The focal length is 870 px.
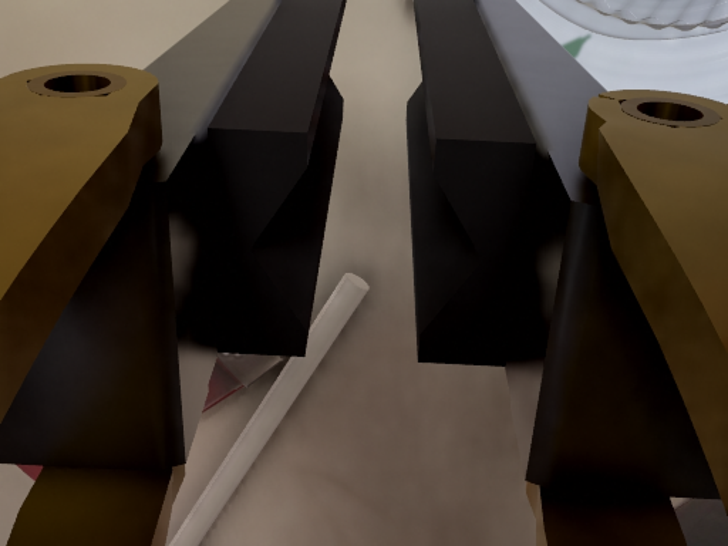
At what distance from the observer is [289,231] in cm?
8.1

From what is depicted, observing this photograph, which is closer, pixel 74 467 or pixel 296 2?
pixel 74 467

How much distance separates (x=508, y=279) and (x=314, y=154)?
39mm

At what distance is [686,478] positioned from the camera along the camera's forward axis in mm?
61

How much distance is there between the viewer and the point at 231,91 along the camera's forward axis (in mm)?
74

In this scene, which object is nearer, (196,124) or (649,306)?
(649,306)

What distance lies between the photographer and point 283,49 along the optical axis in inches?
3.46

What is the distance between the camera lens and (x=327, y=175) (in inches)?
4.06

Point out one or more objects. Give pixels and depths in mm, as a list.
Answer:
- glue stick [340,299]: 213 mm

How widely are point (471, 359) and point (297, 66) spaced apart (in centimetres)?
3.2

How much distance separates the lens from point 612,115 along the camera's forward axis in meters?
0.053

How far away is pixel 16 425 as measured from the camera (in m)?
0.061

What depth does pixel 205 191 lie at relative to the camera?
0.216ft

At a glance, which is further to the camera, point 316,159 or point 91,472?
point 316,159

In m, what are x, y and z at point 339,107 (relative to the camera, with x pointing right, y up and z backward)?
(-0.004, 0.024, -0.127)

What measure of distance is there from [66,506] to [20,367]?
0.031m

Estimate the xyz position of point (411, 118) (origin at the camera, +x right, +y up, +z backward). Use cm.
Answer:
(0.7, 2.2, -12.3)

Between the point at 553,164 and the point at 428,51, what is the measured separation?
0.035 m
